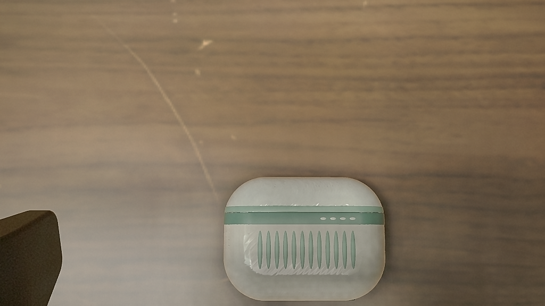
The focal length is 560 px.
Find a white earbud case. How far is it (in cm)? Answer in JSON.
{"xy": [298, 234], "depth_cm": 19.9}
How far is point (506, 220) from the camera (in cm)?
22.2
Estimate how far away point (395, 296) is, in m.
0.217
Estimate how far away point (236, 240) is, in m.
0.200
